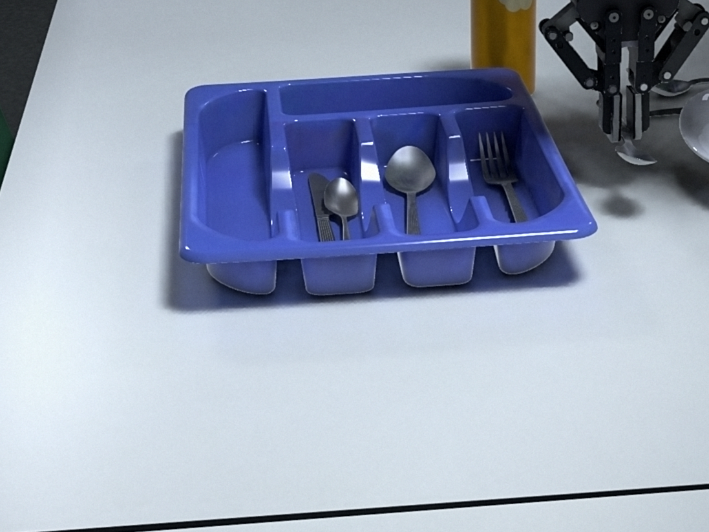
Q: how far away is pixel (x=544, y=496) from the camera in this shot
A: The camera is separated from pixel (x=544, y=496) by 36.4 inches.
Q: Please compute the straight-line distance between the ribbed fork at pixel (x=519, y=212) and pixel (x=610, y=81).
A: Measured point to point, the ribbed fork at pixel (x=519, y=212) and pixel (x=610, y=81) are 4.7 inches apart.
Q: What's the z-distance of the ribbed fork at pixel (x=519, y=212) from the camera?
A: The image puts the ribbed fork at pixel (x=519, y=212) at a depth of 49.1 inches.
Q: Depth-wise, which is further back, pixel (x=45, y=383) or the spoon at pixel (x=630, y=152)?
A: Between pixel (x=45, y=383) and the spoon at pixel (x=630, y=152), the one lying at greater depth is the spoon at pixel (x=630, y=152).
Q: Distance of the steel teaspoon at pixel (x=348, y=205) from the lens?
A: The depth of the steel teaspoon at pixel (x=348, y=205) is 50.4 inches.
